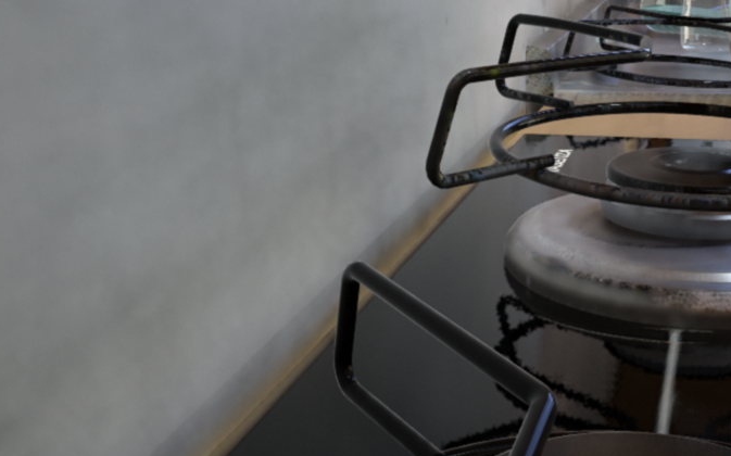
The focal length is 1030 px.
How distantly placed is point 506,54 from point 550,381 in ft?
0.642

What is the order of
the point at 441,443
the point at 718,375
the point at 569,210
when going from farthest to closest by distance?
the point at 569,210, the point at 718,375, the point at 441,443

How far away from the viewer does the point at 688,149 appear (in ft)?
1.256

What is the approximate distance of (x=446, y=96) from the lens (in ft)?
0.984

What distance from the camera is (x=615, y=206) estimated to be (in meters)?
0.354

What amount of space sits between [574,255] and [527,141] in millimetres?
237

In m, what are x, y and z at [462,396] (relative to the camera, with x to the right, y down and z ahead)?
(0.026, 0.045, 0.273)

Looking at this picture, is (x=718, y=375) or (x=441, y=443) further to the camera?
(x=718, y=375)

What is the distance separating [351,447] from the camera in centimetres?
25.0

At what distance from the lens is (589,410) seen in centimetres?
26.1

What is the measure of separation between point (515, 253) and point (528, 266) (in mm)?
13

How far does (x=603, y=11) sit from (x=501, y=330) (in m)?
0.775

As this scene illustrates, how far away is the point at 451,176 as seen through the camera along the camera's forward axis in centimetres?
30.9

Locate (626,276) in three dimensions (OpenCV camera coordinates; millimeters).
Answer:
(83, 15, 321)

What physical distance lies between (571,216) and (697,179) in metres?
0.051

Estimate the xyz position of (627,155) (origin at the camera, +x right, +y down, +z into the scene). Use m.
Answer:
(0.097, -0.027, 0.377)

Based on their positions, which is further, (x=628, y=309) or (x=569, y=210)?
(x=569, y=210)

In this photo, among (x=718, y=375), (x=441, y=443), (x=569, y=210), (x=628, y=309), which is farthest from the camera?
(x=569, y=210)

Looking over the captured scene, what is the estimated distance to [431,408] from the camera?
0.876 feet

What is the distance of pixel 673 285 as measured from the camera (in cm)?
31.3

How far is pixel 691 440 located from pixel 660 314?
14.1cm

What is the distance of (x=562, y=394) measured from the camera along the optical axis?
0.887 ft

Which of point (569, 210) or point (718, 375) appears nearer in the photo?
point (718, 375)
